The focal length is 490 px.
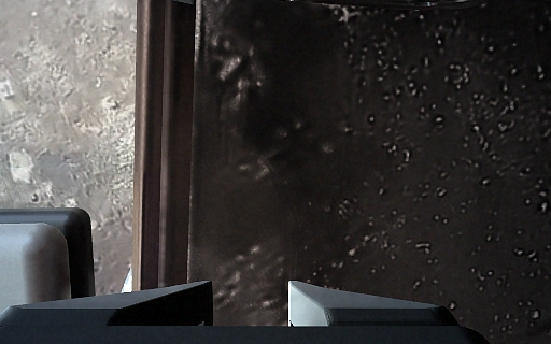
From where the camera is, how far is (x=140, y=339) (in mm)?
63

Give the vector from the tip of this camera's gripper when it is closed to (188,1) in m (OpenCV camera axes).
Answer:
(-0.023, -0.098, 0.027)

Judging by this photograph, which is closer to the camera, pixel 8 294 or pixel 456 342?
pixel 456 342

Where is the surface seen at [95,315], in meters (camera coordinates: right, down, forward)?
(-0.025, 0.020, 0.068)

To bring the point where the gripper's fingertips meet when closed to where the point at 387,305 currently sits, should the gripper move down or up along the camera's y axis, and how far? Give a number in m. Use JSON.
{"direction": "up", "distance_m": 0.019}

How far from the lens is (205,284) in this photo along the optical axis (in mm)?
129

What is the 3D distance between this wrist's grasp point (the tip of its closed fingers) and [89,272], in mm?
702

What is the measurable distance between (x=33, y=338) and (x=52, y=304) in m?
0.012

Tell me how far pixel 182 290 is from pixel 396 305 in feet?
0.163

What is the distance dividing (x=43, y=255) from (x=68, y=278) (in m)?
0.065

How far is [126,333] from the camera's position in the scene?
0.210 ft

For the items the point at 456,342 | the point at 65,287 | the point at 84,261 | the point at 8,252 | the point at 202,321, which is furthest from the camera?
the point at 84,261

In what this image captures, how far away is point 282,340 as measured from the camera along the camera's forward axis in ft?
0.207

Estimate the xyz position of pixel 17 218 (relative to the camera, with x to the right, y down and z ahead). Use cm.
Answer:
(-38.9, 7.1, 73.8)

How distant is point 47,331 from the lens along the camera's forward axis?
6.4 centimetres

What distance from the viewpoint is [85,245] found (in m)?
0.760

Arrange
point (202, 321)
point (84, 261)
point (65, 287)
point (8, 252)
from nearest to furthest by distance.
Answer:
1. point (202, 321)
2. point (8, 252)
3. point (65, 287)
4. point (84, 261)

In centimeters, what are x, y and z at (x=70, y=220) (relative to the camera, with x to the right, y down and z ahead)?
(-31.0, 7.4, 73.9)

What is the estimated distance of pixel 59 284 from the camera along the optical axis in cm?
68.6

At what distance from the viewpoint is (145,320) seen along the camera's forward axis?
8.0 cm

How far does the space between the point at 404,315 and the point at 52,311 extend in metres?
0.049

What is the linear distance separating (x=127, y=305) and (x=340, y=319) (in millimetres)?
32

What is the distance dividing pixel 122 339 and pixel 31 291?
2.253 feet

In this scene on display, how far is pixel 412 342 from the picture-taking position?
63 millimetres

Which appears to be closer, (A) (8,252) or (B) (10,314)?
(B) (10,314)

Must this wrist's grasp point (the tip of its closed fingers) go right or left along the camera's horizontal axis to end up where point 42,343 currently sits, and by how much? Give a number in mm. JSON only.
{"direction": "left", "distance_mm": 23}

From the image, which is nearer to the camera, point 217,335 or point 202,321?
point 217,335
